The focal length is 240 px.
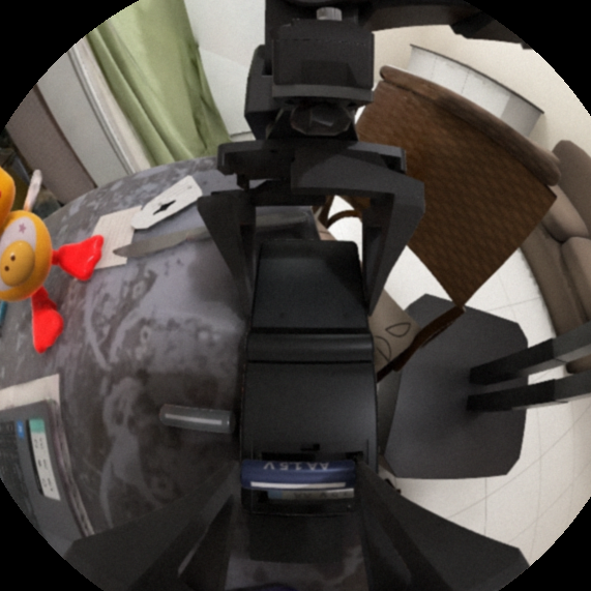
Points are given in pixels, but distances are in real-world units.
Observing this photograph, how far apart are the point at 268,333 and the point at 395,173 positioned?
114 millimetres

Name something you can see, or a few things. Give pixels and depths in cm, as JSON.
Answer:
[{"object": "blue battery", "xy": [261, 475], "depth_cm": 7.7}, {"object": "yellow duck toy", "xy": [38, 244], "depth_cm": 11.4}, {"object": "white paper sheet", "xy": [111, 225], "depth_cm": 21.6}, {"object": "metal knife", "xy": [142, 248], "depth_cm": 19.3}]

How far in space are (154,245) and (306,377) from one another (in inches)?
7.05

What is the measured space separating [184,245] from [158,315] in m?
0.066

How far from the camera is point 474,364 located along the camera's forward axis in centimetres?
62.2

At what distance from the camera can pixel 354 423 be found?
110 mm

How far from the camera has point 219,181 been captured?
23.3cm

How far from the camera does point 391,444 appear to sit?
1.778ft

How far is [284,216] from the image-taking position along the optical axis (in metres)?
0.196

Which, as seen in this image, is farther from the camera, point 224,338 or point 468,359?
point 468,359

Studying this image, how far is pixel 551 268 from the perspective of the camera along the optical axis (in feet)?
2.797

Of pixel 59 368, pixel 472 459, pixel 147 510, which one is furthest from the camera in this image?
pixel 472 459

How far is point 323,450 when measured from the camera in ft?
0.347

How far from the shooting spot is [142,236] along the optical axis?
0.673 ft

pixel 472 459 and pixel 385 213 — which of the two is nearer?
pixel 385 213

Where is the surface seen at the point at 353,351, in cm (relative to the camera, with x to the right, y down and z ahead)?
(3.3, 3.1, 12.9)

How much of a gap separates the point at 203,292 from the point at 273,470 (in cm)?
13.5

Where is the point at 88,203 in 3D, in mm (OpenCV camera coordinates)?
(-317, -145, 250)
